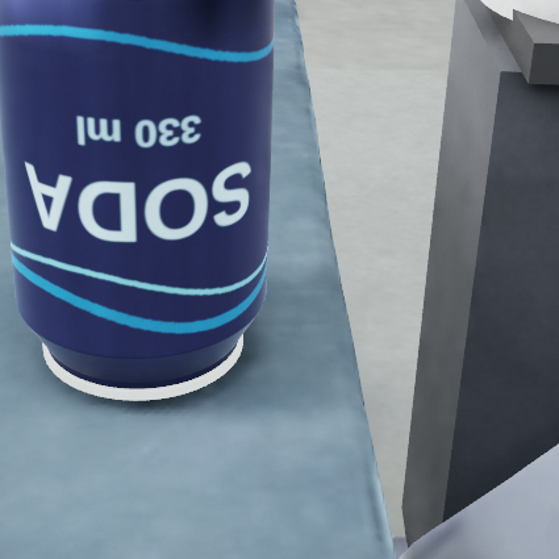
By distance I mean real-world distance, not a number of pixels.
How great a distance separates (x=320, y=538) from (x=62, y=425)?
0.070 m

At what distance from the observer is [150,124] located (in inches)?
9.31

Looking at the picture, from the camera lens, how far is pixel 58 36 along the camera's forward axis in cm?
22.9

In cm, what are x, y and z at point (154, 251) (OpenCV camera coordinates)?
(-2.8, -0.6, 25.2)

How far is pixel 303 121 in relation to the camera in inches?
17.25

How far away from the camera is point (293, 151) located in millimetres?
413

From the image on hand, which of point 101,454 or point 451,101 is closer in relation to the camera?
point 101,454

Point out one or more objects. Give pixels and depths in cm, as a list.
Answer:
- blue can [187, 38]: 23.0 cm

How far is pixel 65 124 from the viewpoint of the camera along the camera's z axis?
0.782 feet

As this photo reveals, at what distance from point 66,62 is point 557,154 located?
13.47 inches

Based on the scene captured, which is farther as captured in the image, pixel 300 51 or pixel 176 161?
pixel 300 51

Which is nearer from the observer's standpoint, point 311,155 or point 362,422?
point 362,422

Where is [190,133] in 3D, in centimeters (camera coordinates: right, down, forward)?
(-1.9, -3.1, 24.1)

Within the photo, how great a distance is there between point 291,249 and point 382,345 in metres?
1.340

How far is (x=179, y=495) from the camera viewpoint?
25.1cm

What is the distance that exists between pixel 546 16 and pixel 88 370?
323 millimetres

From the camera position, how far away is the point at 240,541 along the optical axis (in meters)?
0.239

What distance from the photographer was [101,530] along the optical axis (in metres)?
0.241
